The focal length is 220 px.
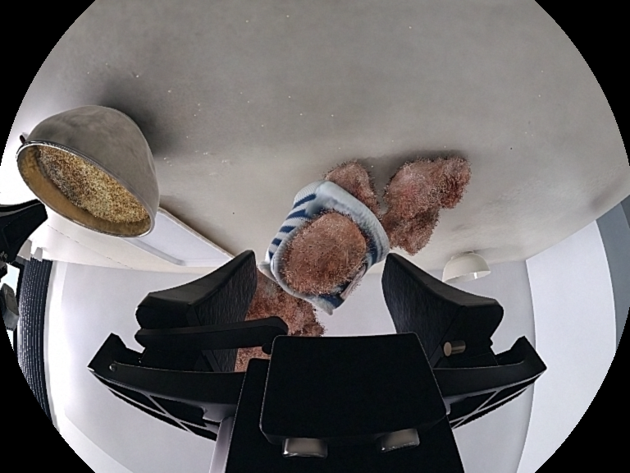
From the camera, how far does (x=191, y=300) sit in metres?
0.056

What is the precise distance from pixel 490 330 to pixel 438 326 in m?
0.021

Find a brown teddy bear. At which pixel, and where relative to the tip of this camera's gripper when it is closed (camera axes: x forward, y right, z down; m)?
(330, 250), offset (-0.029, 0.003, -0.010)

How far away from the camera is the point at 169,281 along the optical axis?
608 mm

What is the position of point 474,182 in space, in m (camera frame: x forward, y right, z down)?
(0.195, 0.175, -0.059)

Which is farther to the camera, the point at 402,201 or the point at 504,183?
the point at 504,183

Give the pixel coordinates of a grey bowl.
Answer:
[99, 132]

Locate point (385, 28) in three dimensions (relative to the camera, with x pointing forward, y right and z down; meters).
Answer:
(0.076, 0.037, -0.109)

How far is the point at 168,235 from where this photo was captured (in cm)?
32.1

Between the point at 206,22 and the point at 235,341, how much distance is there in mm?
143

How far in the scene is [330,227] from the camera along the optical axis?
103 millimetres

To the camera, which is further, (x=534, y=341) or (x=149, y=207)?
(x=534, y=341)

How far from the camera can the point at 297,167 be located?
189mm

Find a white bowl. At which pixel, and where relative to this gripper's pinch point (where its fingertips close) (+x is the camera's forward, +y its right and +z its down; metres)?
(467, 268), offset (0.255, 0.311, 0.049)

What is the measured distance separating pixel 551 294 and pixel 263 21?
0.904 m

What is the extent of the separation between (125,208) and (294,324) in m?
0.174

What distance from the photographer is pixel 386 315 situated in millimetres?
543

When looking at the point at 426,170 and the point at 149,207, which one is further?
the point at 426,170

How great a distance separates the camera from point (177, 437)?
0.408 meters

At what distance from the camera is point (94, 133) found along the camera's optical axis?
0.068 m
